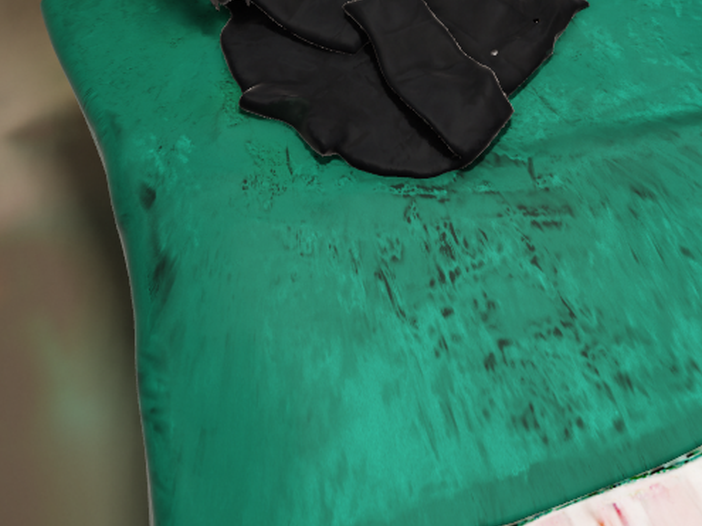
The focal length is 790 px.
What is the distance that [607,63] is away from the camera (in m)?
1.44

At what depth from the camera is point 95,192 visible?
6.766 feet

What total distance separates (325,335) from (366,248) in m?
0.16

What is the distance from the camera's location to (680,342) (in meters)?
1.21

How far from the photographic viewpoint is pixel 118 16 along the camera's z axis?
1590mm

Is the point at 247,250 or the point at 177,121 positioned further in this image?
the point at 177,121

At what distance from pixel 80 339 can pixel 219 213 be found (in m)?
0.72

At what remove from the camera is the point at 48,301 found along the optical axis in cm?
194.6

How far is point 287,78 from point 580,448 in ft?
2.73

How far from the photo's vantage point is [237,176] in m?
1.38

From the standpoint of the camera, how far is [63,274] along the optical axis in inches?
77.65

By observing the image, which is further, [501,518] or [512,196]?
[512,196]

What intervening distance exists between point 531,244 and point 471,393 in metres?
0.27

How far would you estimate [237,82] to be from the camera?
148.2cm

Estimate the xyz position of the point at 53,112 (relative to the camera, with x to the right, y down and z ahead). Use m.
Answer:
(-0.776, -0.401, 2.181)

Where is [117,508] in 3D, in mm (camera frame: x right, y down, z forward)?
(-476, 507, 1726)

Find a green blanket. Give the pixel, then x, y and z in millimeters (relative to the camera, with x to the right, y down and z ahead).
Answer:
[355, 355], at (11, 143, 1244)

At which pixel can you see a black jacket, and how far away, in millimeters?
(355, 71), 1462 millimeters
